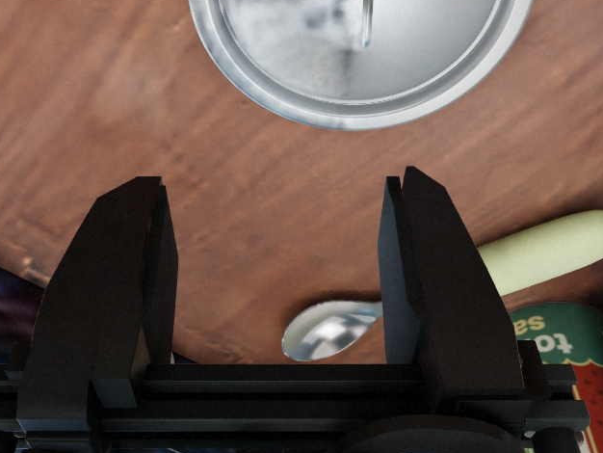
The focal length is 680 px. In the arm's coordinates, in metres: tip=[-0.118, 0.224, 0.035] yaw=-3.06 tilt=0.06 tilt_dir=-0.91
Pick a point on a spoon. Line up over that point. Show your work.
Spoon: pixel (541, 259)
Spot straight below the gripper: (288, 34)
Gap right in the image ≈ 0.092 m
Gap up in the image ≈ -0.082 m
Image right, in the arm's axes = (cos(yaw), sin(yaw)) = (cos(-3.06), sin(-3.06)) = (-0.997, -0.082)
Image up, in the arm's axes = (-sin(yaw), cos(yaw)) = (0.082, -0.997)
Move = gap right * image right + gap up * image up = 0.092 * (-0.997, -0.082) + (-0.082) * (0.082, -0.997) = (-0.098, 0.074) m
New position = tip + move = (-0.118, 0.224) + (-0.098, 0.074) = (-0.216, 0.298) m
Length of the move = sqrt((-0.098)^2 + 0.074^2) = 0.123 m
Lined up to begin with (within 0.02 m)? 0.123 >= 0.02, so no
